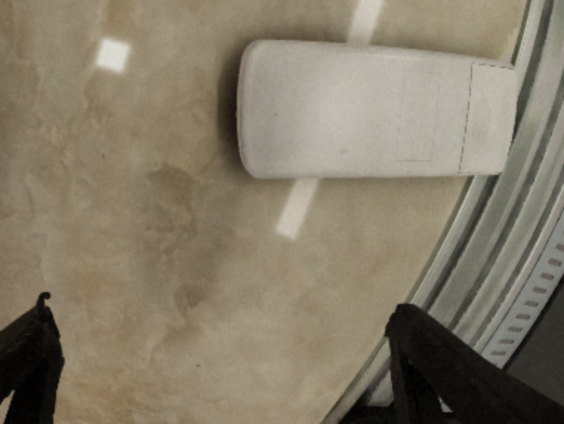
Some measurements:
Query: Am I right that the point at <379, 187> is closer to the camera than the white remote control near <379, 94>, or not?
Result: No.
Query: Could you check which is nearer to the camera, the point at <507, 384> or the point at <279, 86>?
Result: Closer: the point at <507, 384>
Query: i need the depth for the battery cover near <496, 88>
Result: Looks like 0.158 meters.
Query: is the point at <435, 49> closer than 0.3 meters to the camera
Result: Yes.
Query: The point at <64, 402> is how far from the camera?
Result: Its depth is about 0.213 meters.
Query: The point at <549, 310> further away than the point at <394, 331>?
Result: Yes.
